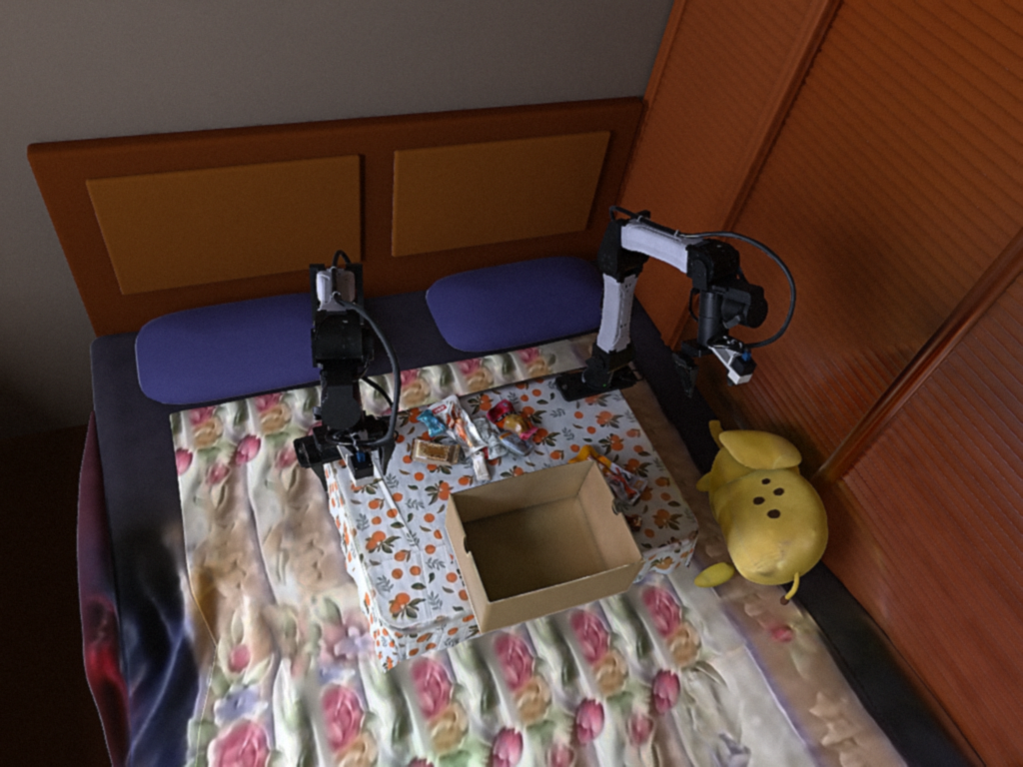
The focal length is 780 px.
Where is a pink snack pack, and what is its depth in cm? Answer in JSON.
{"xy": [510, 418], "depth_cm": 174.4}
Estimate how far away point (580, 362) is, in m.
2.31
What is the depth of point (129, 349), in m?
2.10
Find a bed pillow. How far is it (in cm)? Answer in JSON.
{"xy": [246, 363], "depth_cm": 199.1}
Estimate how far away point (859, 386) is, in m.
1.76
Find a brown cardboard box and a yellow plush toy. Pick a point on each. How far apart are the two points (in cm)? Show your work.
Brown cardboard box: at (529, 519), depth ≈ 161.4 cm
Yellow plush toy: at (768, 540), depth ≈ 168.7 cm
Gap across the image ≈ 52.3 cm
Depth gap = 168.7 - 161.4 = 7.3 cm
Straight-line distance = √(gap across the image² + depth gap²) = √(52.3² + 7.3²) = 52.8 cm
